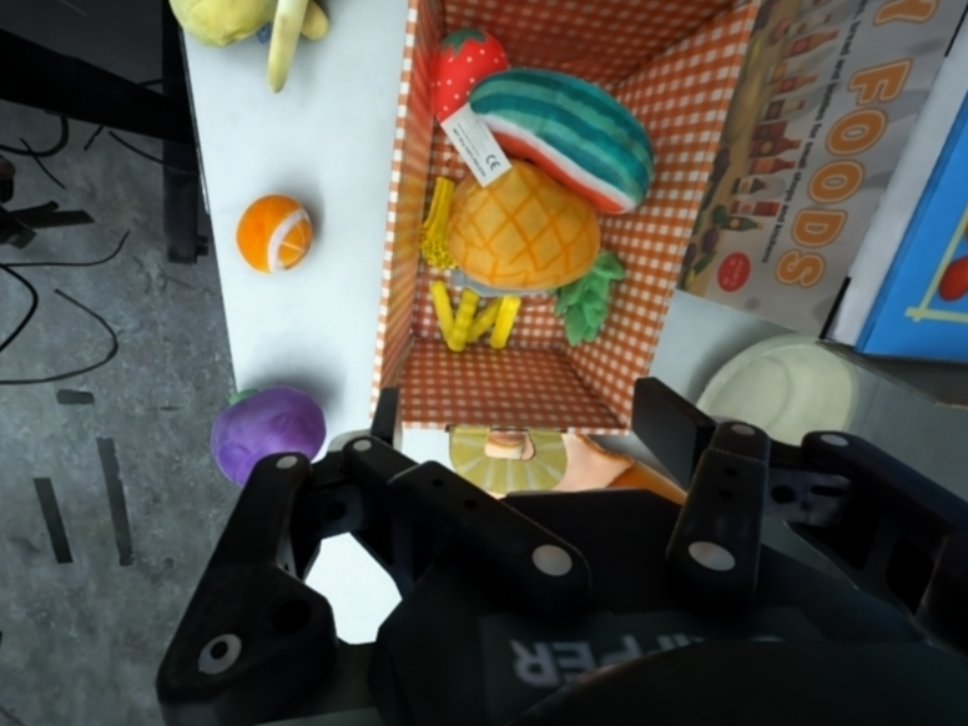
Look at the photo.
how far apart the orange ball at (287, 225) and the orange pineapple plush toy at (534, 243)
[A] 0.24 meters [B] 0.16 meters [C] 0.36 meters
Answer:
B
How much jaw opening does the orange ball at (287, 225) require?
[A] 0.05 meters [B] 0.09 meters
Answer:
A
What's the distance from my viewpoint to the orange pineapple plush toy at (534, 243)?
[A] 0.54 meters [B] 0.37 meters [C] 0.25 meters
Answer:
C
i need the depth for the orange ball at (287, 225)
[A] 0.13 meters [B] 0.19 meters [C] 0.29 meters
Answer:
C
